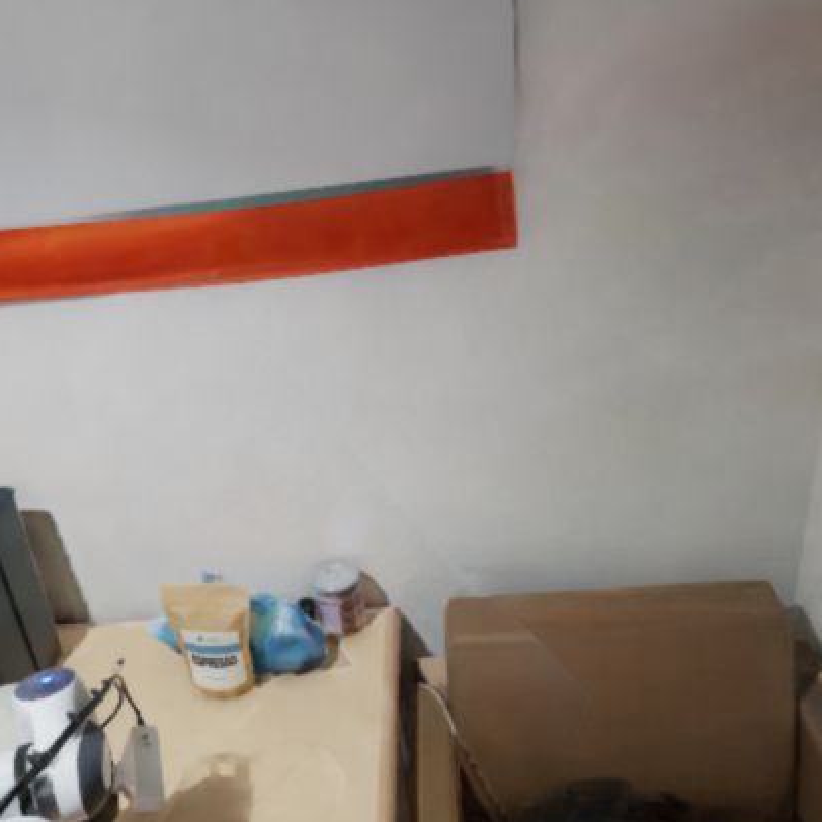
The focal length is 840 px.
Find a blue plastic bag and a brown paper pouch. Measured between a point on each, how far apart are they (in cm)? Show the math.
Blue plastic bag: at (280, 636), depth: about 145.0 cm
Brown paper pouch: at (215, 665), depth: about 143.0 cm
Gap across the image: about 11.6 cm
Depth gap = 145.0 - 143.0 = 2.0 cm
Total distance = sqrt(gap across the image^2 + depth gap^2) = sqrt(11.6^2 + 2.0^2) = 11.8 cm
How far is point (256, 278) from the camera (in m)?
1.345
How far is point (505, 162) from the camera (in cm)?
124.7
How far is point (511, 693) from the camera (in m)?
1.445
